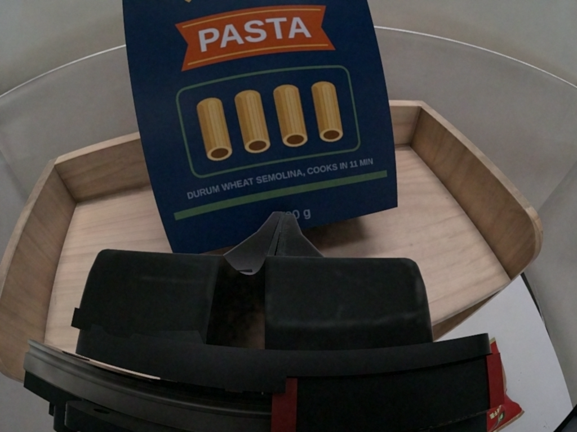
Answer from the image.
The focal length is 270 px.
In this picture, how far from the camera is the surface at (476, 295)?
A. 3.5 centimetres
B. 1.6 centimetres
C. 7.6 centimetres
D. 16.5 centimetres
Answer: D
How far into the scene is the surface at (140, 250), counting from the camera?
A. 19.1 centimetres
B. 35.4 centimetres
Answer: A
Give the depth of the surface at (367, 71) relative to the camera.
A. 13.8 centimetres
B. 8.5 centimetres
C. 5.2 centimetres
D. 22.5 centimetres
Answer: A
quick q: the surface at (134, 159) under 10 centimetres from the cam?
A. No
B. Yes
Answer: A
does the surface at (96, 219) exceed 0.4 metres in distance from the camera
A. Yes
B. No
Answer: B
